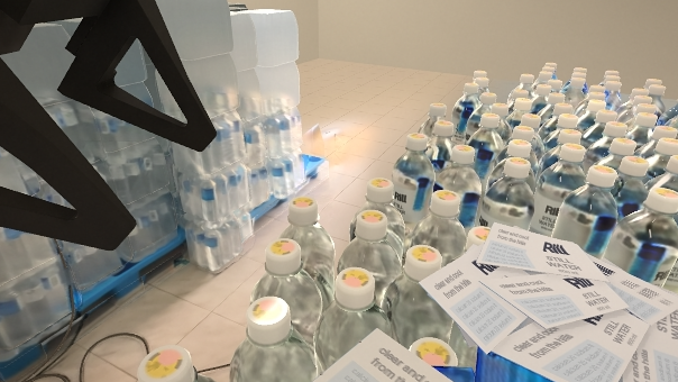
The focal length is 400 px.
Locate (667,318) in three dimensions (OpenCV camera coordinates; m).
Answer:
(0.195, 0.076, 0.237)

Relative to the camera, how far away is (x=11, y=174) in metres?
1.215

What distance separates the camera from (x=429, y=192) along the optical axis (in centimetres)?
56.6

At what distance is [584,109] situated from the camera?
0.786m

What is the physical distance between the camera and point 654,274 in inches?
16.61

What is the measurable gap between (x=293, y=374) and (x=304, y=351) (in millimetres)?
18

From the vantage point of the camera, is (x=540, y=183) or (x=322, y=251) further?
(x=540, y=183)

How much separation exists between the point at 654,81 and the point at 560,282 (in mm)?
880

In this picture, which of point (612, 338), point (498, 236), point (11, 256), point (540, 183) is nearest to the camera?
point (612, 338)

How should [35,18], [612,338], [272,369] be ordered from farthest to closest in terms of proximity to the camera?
[272,369] → [612,338] → [35,18]

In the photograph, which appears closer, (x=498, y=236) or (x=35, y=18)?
(x=35, y=18)

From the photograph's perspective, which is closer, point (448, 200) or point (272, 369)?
point (272, 369)

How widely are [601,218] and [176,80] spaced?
46.8 cm

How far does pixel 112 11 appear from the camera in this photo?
18.9cm

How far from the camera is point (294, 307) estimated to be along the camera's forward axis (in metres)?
0.319

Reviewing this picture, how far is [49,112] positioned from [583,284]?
5.299 ft

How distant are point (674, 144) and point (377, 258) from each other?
466mm

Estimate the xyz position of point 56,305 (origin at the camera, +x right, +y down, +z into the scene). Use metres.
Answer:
(-0.992, 0.401, 1.426)

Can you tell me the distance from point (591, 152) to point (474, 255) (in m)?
0.469

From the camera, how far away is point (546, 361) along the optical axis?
0.207 m

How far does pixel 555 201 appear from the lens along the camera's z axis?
1.751ft

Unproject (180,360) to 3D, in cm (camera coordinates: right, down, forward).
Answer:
(-8.9, 9.5, 22.6)

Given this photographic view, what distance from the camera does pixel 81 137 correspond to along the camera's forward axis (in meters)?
1.463
